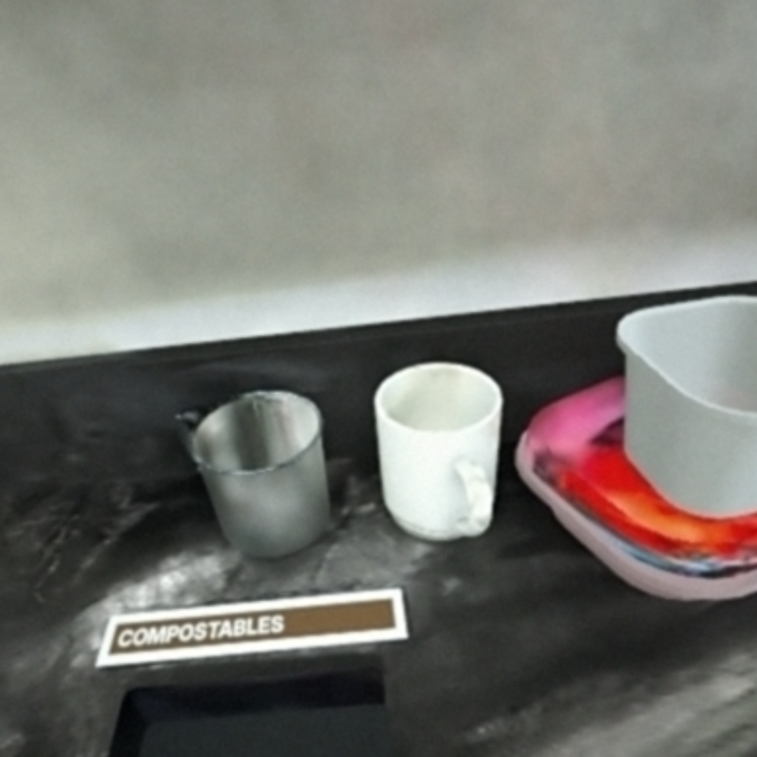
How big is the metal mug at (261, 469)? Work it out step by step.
Physical size ≈ 11.1 cm
Edge pixels: (241, 394), (285, 553)
Apparent size = √((285 - 241)² + (553 - 394)²) = 165 px
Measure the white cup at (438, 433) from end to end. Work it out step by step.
Physical size ≈ 11.5 cm
Edge pixels: (438, 362), (438, 540)
Apparent size = 540 - 362 = 178 px
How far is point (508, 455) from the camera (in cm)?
46.3
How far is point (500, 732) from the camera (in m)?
0.305
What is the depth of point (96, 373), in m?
0.424
